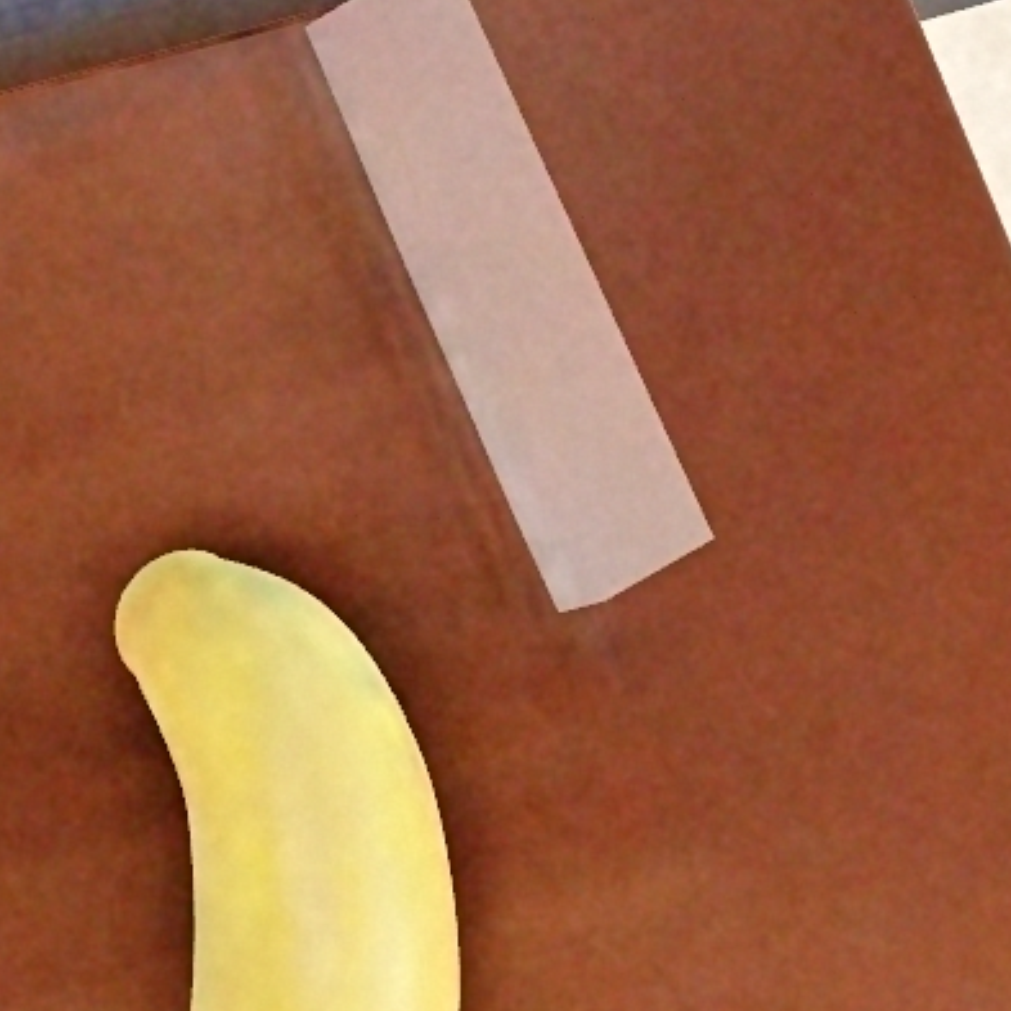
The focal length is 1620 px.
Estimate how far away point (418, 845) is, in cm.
19.0
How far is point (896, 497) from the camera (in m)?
0.223
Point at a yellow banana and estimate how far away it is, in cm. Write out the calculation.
Pixel: (315, 760)
Opposite edges: (190, 841), (436, 801)
Size in the image = sqrt((436 - 190)**2 + (841 - 801)**2) = 249 px
True size ~ 3.0 cm
Distance = focal length * true size / size in the image = 1620 * 3.0 / 249 = 19.5 cm
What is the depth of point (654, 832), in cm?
21.2
